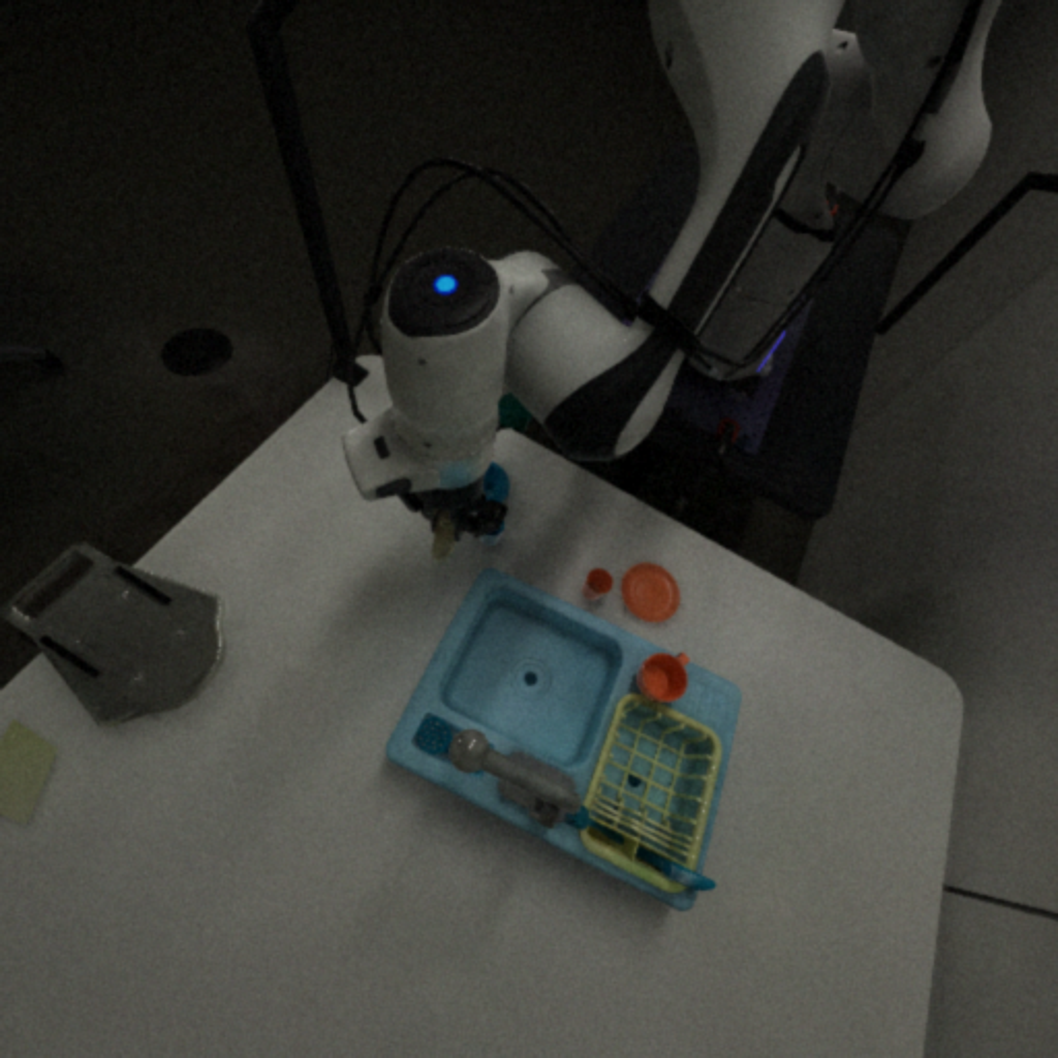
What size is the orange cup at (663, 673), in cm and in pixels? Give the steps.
Actual size ~ 6.2 cm
Edges: (663, 652), (663, 702)
Size in pixels = 702 - 652 = 50 px
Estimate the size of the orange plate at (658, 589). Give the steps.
Actual size ~ 10.1 cm
Edges: (628, 570), (673, 615)
Size in pixels = sqrt((673 - 628)**2 + (615 - 570)**2) = 64 px
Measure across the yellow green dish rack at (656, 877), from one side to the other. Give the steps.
Actual size ~ 14.2 cm
Edges: (593, 772), (708, 811)
Size in pixels = sqrt((708 - 593)**2 + (811 - 772)**2) = 121 px
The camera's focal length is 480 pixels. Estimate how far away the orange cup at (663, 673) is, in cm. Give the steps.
Distance from the camera = focal length * actual size / size in pixels = 480 * 6.2 / 50 = 59.5 cm
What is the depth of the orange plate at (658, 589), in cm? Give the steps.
Distance from the camera = focal length * actual size / size in pixels = 480 * 10.1 / 64 = 75.8 cm
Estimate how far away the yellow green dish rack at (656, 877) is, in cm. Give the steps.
Distance from the camera = focal length * actual size / size in pixels = 480 * 14.2 / 121 = 56.3 cm
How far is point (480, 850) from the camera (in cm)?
61.2
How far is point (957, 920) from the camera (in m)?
0.63
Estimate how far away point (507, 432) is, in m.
0.89
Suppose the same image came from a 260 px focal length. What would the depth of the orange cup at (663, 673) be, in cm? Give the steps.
Distance from the camera = focal length * actual size / size in pixels = 260 * 6.2 / 50 = 32.2 cm
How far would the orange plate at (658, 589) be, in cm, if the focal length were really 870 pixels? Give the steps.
Distance from the camera = focal length * actual size / size in pixels = 870 * 10.1 / 64 = 137.3 cm
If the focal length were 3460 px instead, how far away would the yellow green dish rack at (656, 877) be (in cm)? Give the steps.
Distance from the camera = focal length * actual size / size in pixels = 3460 * 14.2 / 121 = 406.0 cm
